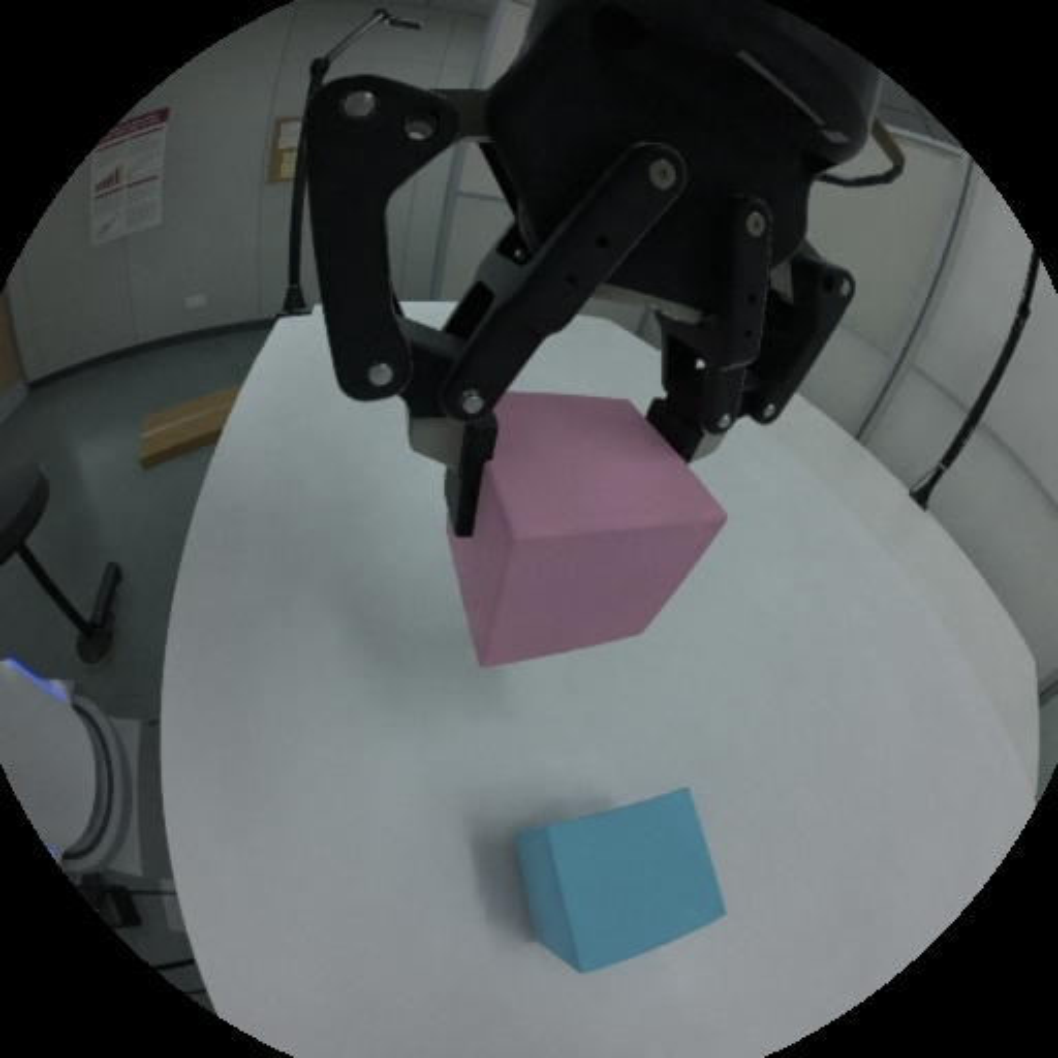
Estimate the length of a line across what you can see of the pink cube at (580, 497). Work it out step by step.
Real span ≈ 8.2 cm
Edges: (557, 393), (612, 640)
Span in pixels = √((612 − 557)² + (640 − 393)²) = 253 px
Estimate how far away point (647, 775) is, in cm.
18.1
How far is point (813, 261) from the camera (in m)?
0.071
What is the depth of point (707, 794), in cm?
17.5
